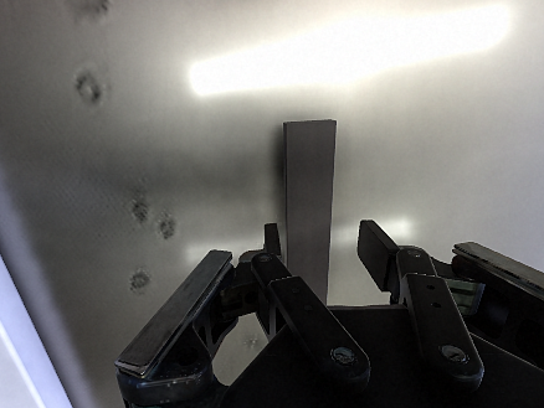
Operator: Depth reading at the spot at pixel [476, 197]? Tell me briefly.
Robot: Approximately 18.9 cm.
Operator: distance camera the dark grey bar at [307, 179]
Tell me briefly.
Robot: Looks like 16.4 cm.
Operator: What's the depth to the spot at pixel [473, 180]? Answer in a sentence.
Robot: The depth is 18.5 cm.
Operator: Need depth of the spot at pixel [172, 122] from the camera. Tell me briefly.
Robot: About 16.4 cm from the camera.
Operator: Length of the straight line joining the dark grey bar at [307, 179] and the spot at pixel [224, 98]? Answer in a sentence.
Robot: It comes to 6.2 cm.
